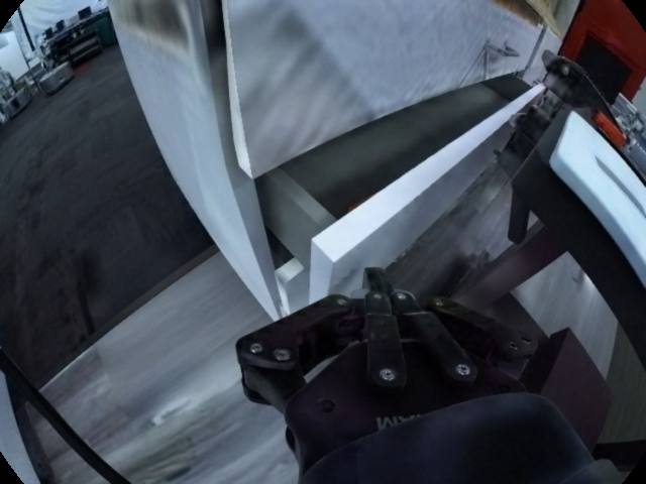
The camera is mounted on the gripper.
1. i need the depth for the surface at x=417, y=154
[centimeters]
33.4
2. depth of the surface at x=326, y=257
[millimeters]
136
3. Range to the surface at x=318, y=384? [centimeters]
7.3
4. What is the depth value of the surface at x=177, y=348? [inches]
26.8
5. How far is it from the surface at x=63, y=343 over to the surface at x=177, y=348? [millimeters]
553
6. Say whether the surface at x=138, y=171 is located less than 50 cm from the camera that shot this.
No.
